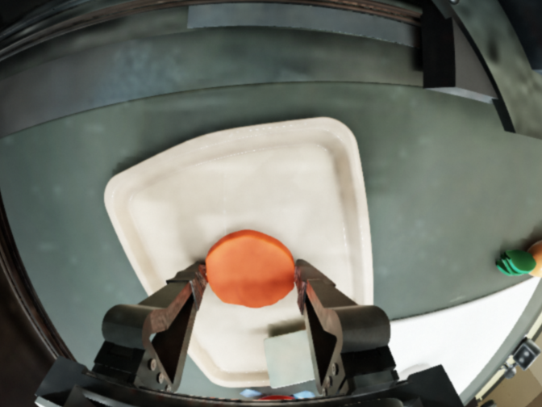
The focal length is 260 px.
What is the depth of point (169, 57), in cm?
12.4
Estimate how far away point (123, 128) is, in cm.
13.4
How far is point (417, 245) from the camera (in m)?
0.156
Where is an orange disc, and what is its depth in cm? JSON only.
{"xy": [268, 262], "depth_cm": 14.4}
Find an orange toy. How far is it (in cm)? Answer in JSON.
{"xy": [539, 261], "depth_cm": 13.6}
